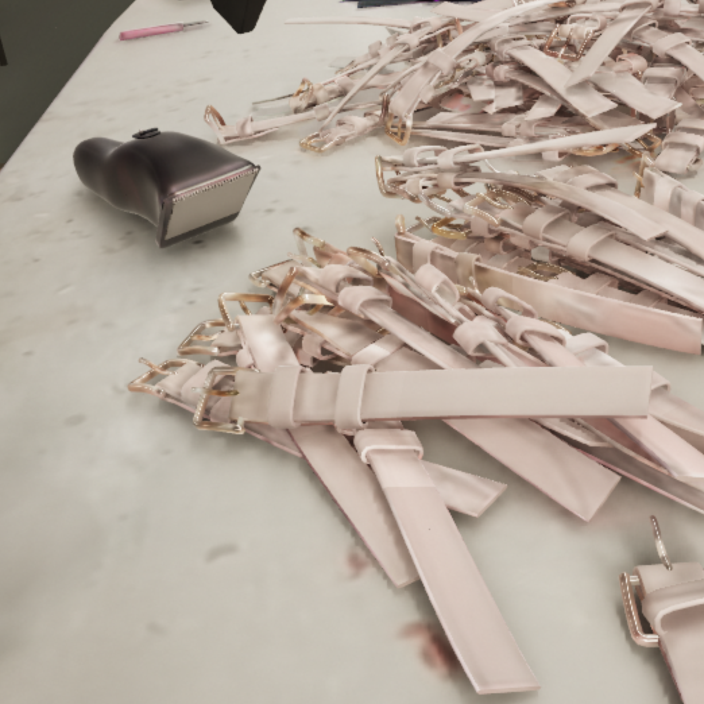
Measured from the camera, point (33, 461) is 0.38 m away.
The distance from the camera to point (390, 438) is 0.34 m.
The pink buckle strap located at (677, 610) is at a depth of 0.26 m.
